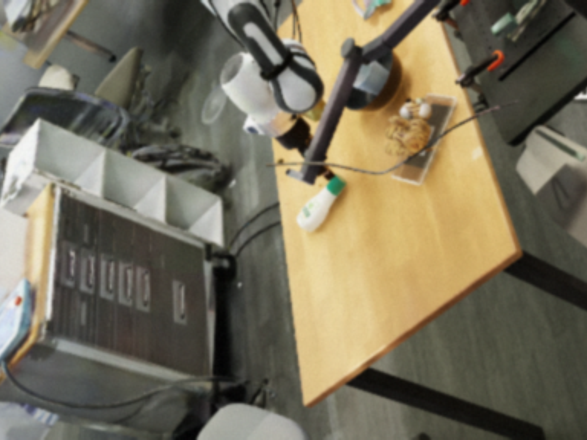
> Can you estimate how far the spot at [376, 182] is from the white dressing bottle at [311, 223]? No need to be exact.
Looks like 0.2 m.
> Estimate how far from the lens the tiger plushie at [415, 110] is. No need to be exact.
Approximately 1.8 m.
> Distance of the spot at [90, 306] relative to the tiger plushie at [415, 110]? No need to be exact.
I get 1.7 m.
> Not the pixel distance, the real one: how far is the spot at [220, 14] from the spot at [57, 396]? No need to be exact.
~2.0 m
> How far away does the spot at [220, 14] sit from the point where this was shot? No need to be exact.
Around 1.7 m.
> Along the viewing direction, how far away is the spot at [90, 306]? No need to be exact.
Roughly 3.1 m.
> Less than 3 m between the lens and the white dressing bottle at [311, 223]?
yep
